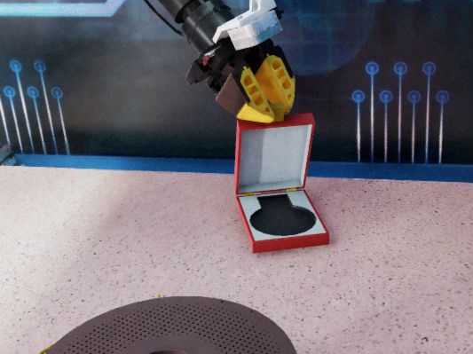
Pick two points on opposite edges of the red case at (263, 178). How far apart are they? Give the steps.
Actual size ~ 8.8 cm
Opposite edges: (234, 182), (307, 173)
Size in the image = sqrt((307 - 234)**2 + (182 - 173)**2) = 74 px
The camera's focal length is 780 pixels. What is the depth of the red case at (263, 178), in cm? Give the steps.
Distance = focal length * actual size / size in the image = 780 * 8.8 / 74 = 92.8 cm
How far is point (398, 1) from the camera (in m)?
0.98
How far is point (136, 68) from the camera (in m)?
1.07
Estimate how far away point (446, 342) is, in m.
0.70
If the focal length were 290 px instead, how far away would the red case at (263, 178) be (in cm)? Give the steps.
Distance = focal length * actual size / size in the image = 290 * 8.8 / 74 = 34.5 cm
